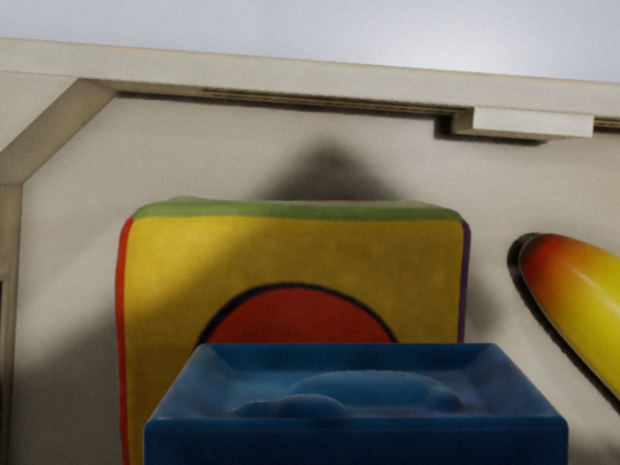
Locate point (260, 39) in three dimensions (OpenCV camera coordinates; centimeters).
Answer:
(-1.5, -5.8, 29.7)

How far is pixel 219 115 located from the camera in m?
0.294

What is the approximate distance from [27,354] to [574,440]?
0.166m

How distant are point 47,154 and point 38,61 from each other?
0.159ft

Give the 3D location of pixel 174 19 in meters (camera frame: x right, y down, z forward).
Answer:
(-0.040, -0.063, 0.297)

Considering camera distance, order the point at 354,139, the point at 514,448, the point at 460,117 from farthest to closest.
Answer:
the point at 354,139 > the point at 460,117 > the point at 514,448

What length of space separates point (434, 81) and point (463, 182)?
5.7 centimetres

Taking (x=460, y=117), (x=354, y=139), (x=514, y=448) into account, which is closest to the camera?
(x=514, y=448)

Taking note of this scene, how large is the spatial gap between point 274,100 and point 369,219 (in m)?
0.078

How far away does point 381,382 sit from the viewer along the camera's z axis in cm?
15.3

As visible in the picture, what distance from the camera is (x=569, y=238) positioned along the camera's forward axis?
0.277 meters

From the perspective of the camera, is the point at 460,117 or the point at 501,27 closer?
the point at 460,117

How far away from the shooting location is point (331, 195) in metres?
0.295

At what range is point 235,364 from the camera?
0.570 feet

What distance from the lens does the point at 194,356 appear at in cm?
16.7

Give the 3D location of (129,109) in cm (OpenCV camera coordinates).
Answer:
(-5.3, -3.6, 29.4)

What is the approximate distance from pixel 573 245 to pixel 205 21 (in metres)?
0.126

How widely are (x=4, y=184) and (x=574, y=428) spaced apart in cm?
18.1

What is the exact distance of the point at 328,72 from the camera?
0.243m

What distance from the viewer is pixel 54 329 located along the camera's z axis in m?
0.300

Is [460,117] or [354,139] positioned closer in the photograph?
[460,117]

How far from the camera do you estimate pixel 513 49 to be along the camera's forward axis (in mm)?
295
